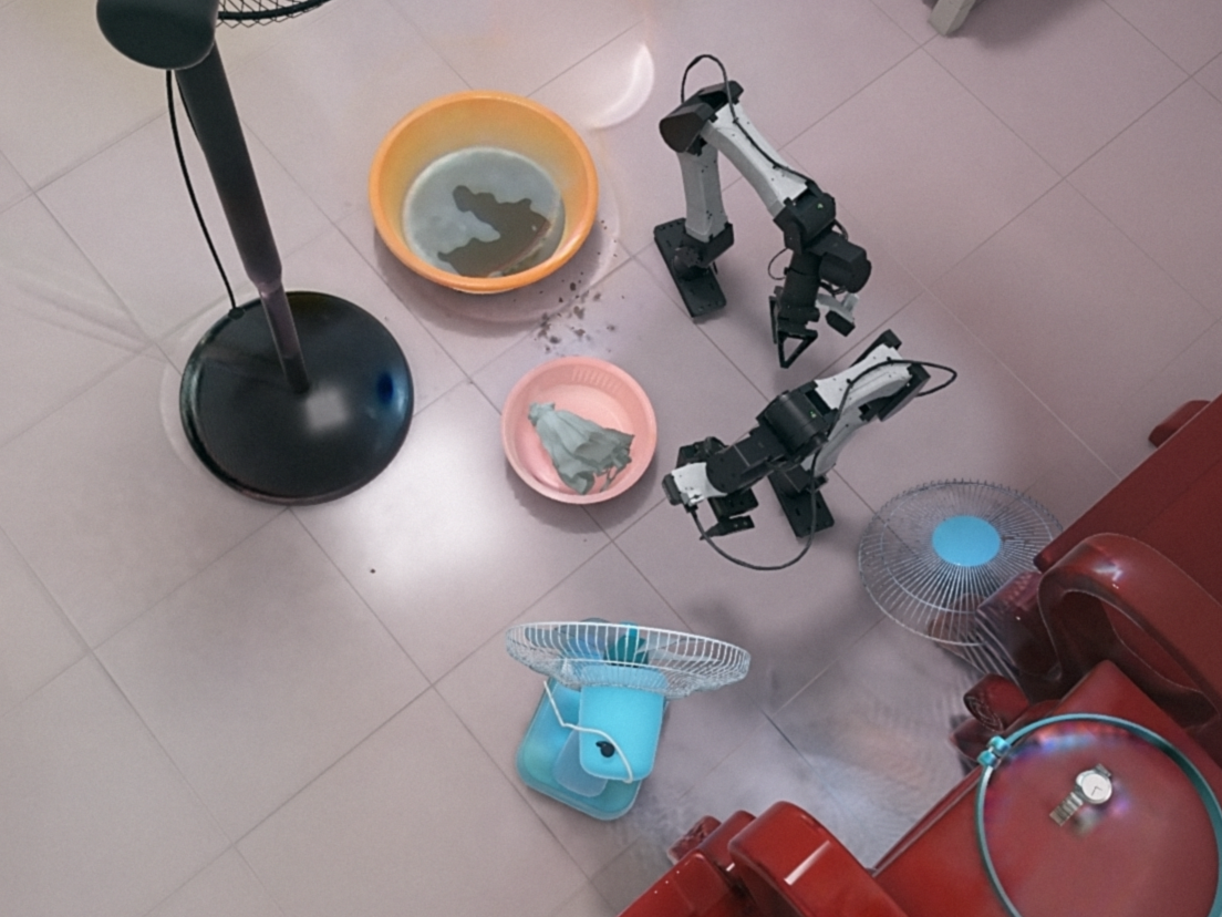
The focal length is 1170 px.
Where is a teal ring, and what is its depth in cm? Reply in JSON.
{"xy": [1220, 900], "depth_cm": 147.9}
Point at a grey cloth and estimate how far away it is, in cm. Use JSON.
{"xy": [577, 464], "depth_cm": 203.6}
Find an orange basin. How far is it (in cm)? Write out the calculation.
Pixel: (506, 218)
Edges: (368, 192), (598, 192)
Size in pixels = 598 - 368 = 230 px
True size ≈ 41.5 cm
Depth = focal length · true size / size in pixels = 1170 · 41.5 / 230 = 211.1 cm
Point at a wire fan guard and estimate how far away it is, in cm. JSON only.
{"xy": [973, 537], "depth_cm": 195.9}
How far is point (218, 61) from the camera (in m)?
1.27
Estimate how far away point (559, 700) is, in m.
1.91
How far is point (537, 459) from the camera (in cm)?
209.7
